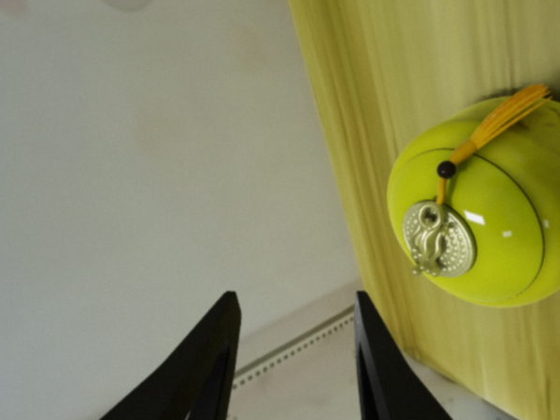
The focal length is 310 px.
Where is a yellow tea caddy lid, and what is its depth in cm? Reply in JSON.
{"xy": [473, 230], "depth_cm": 16.5}
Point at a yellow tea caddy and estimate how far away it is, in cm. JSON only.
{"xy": [552, 170], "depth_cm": 14.9}
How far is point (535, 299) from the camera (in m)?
0.177
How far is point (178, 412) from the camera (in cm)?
6.4
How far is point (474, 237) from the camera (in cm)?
16.6
